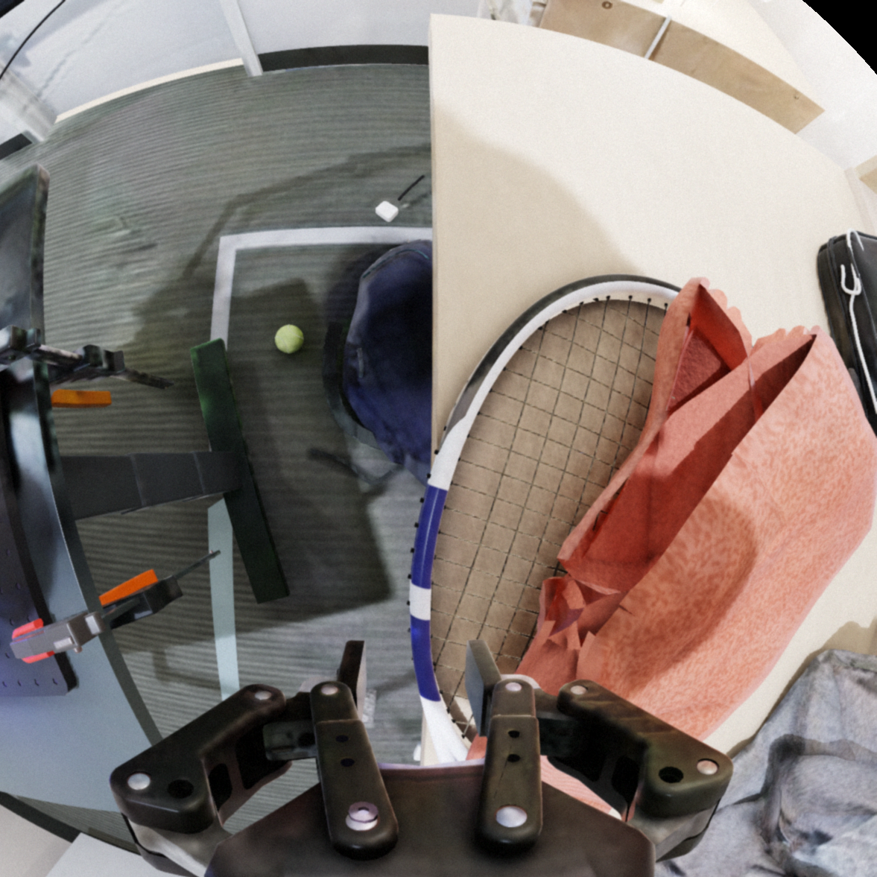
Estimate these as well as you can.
Sighting down the gripper, is the spot at (565, 676) within 30 millimeters of that line? Answer yes or no.
Answer: No.
Where is the tennis racket at (456, 748) left-right relative to the gripper fingers, and how far?
Answer: 27 millimeters to the right.
How much further along its pointing direction must the tool tip go to reach the level of the tennis racket at (456, 748)?
Answer: 57 millimeters.
Work out how far the gripper fingertips are from the spot at (638, 299).
Answer: 244 millimeters, roughly.
what's the side-to-side gap from the fingers to the spot at (513, 194)
Answer: From here, 67 millimeters to the right.
What's the image-vertical offset of the tennis racket at (456, 748) from the gripper's line in the wrist camera?
Answer: It's 92 millimeters down.
